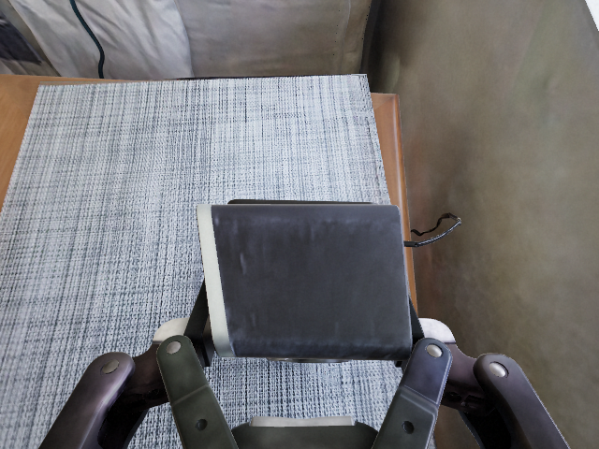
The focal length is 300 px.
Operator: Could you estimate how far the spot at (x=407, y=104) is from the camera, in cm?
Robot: It's roughly 53.4 centimeters from the lens.
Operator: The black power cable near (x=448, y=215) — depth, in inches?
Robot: It's 8.7 inches away.
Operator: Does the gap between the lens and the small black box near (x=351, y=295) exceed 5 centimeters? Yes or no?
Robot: yes
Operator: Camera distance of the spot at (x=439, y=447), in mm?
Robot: Approximately 345 millimeters.
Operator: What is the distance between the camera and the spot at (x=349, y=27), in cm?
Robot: About 51.6 centimeters from the camera.
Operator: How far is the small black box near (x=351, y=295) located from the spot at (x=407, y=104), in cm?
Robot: 51.4 centimeters
